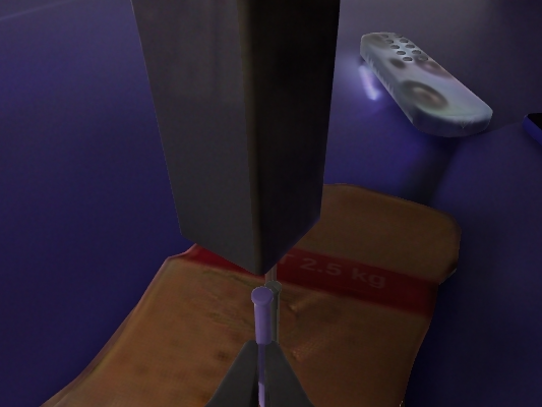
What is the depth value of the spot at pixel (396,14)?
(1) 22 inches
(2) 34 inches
1
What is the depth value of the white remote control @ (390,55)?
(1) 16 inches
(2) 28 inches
1
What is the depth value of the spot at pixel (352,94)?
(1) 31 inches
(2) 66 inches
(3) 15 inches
3
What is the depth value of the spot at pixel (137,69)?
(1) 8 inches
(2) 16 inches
2
